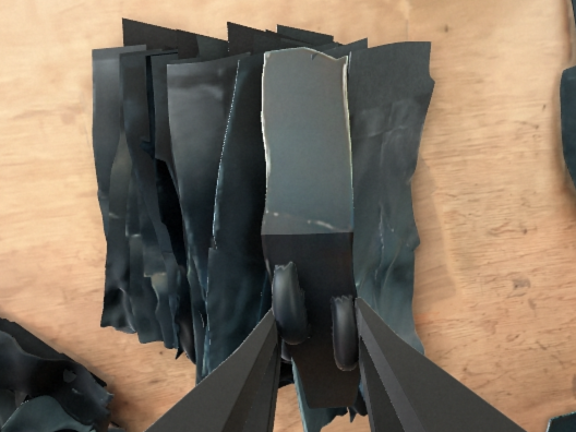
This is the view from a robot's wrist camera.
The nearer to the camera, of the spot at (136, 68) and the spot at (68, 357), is the spot at (136, 68).
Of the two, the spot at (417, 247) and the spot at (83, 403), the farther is the spot at (83, 403).
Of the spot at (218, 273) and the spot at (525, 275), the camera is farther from the spot at (525, 275).
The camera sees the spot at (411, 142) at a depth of 169 millimetres.
